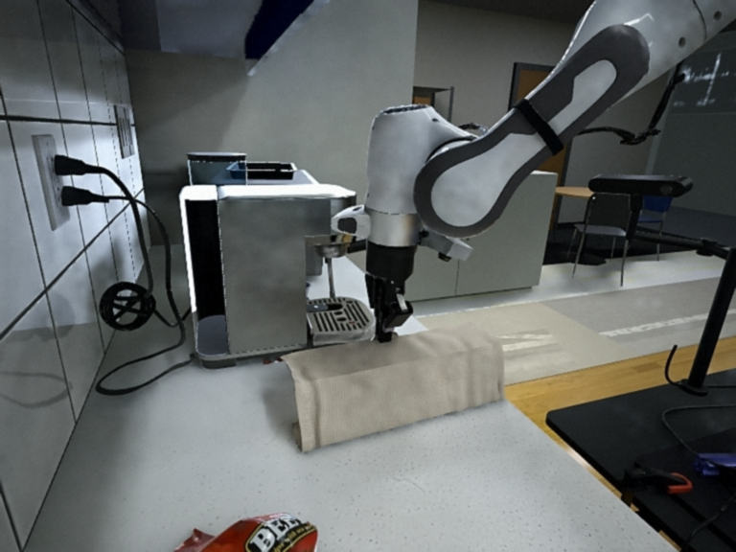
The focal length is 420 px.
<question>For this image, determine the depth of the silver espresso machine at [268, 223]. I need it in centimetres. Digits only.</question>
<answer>68</answer>
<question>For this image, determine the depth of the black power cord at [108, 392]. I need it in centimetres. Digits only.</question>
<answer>62</answer>
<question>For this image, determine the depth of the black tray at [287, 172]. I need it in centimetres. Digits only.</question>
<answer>117</answer>
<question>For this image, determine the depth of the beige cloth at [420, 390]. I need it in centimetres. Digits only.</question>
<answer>62</answer>
